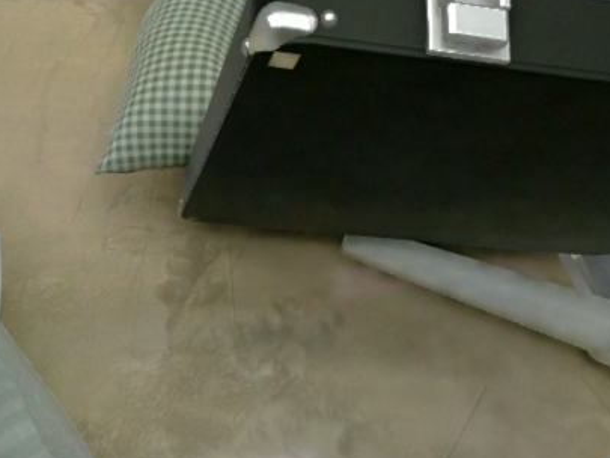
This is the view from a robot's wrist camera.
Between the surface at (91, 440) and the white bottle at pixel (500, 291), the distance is 270 mm.
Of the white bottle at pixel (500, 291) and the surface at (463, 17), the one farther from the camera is the white bottle at pixel (500, 291).
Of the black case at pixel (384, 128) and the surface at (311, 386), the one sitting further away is the surface at (311, 386).
